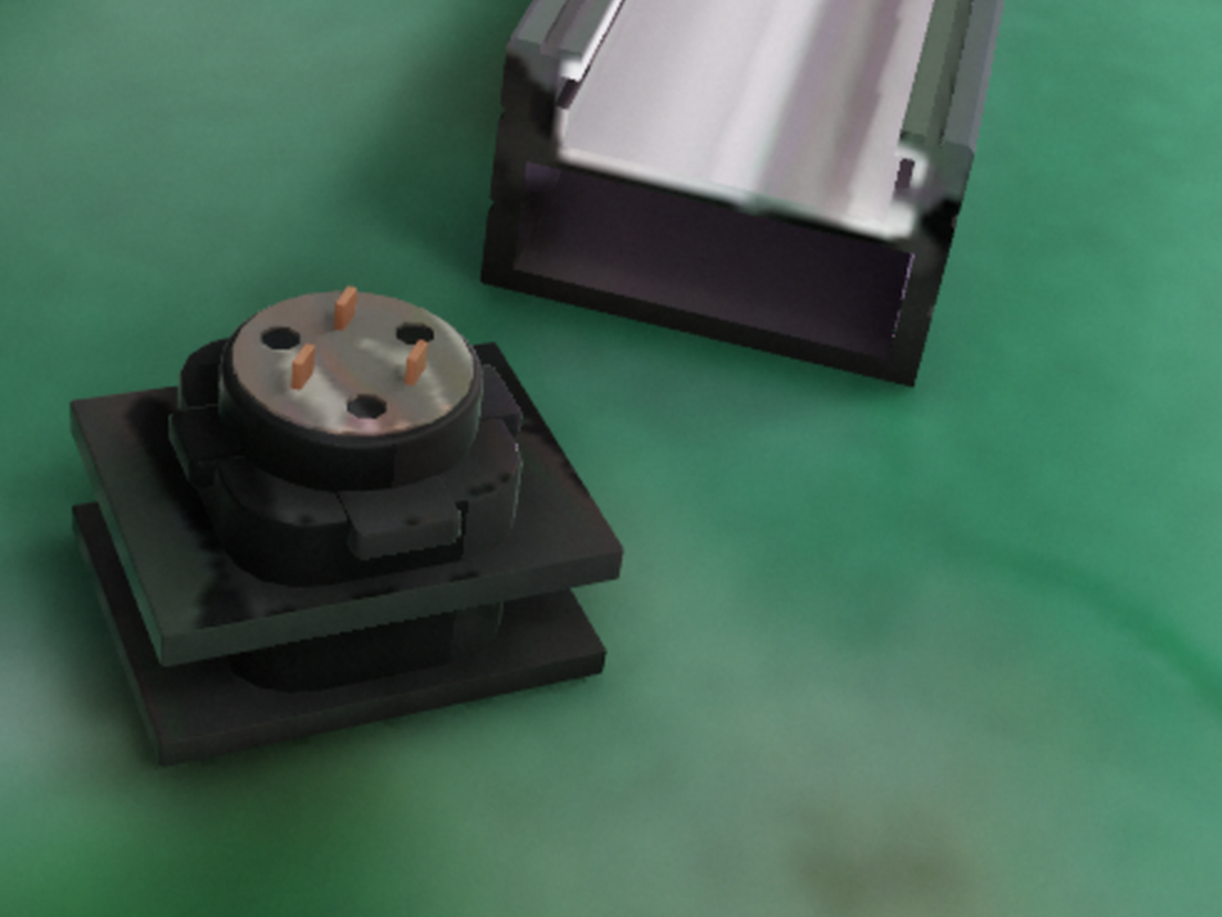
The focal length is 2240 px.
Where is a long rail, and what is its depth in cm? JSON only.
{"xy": [707, 11], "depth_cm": 34.8}
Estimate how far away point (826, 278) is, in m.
0.33
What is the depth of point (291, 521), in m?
0.23
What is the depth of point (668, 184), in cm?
30.9
